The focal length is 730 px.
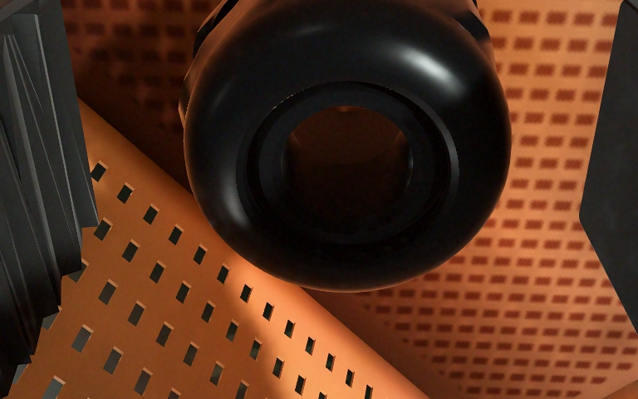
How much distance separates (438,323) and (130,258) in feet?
0.216

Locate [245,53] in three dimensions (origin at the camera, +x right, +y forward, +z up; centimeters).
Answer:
(-0.8, 7.6, 1.5)

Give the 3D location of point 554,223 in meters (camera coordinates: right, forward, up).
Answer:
(0.045, 0.140, -0.005)

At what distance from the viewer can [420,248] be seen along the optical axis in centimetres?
8.6

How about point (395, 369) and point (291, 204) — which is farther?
point (395, 369)

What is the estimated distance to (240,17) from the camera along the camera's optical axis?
0.083m

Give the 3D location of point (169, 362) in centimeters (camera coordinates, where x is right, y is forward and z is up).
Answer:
(-2.4, 11.7, -2.6)

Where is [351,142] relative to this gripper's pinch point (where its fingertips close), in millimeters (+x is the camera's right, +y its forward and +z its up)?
(3, 35, 0)

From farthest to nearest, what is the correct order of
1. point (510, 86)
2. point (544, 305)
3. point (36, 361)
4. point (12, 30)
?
point (544, 305) > point (510, 86) > point (36, 361) > point (12, 30)

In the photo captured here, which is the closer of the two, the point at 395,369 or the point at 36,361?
the point at 36,361

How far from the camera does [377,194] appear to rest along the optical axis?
0.091m

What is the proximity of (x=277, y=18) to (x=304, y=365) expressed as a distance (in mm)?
82

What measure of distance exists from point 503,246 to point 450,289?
14mm

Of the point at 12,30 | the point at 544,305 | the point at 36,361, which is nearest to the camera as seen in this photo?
the point at 12,30

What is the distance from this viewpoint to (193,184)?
0.085 m

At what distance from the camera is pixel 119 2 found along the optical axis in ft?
0.392

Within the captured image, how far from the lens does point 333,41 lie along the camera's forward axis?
7.4 cm

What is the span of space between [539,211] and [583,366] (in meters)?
0.043

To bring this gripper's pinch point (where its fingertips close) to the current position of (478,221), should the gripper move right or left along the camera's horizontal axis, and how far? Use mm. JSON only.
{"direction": "right", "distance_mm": 17}

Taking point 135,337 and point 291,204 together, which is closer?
point 291,204

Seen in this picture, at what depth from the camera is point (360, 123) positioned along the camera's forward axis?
0.123 meters

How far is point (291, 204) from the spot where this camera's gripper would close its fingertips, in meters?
0.012

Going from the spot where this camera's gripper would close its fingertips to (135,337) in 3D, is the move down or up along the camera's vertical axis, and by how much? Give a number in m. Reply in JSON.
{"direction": "down", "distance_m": 0.031}

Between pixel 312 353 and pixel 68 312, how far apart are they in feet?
0.171

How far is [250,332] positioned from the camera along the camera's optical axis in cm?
13.3

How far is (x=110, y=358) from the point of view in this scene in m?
0.166

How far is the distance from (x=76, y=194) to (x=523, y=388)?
116mm
